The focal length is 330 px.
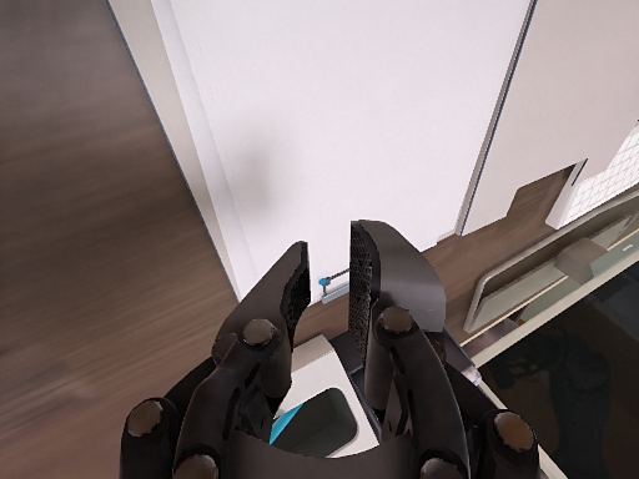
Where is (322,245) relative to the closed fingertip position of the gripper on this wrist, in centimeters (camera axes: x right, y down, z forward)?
(-0.2, 0.2, 12.0)

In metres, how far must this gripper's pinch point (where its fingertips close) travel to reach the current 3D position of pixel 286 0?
0.11

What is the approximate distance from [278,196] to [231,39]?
0.09 meters

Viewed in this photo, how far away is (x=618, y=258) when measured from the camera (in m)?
0.49

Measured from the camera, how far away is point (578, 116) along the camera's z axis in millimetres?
309

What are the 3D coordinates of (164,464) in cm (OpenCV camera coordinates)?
(-3.3, 4.8, 7.0)

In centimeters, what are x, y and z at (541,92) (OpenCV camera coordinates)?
(17.9, -11.8, 26.3)

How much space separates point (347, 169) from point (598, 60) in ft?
0.79

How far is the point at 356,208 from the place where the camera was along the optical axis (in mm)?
247

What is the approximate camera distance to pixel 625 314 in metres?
0.43

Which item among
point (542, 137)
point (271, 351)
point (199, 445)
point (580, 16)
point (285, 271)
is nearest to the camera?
point (199, 445)

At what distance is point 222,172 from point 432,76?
144 millimetres

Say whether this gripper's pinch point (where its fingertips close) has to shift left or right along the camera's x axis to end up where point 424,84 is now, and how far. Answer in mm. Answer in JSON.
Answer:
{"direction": "right", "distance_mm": 63}

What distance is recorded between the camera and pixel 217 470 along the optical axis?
0.06m

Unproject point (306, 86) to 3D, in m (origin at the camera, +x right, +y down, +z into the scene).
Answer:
(-0.007, -0.080, 0.170)

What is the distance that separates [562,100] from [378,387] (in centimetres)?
31.4

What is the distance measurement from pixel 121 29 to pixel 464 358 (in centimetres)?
39.3

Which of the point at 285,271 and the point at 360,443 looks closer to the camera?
the point at 285,271

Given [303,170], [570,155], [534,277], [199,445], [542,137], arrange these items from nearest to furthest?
[199,445], [303,170], [542,137], [570,155], [534,277]

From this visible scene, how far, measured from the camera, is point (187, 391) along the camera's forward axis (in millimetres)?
86

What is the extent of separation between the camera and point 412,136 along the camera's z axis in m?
0.23

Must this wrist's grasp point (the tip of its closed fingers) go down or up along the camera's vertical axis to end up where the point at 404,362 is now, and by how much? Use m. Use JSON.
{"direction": "down", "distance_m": 0.024}

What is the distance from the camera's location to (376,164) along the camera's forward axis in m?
0.23

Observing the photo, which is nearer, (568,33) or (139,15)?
(139,15)

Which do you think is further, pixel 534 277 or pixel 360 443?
pixel 534 277

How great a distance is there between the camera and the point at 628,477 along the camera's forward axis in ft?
1.03

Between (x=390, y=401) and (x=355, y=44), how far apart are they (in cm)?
16.7
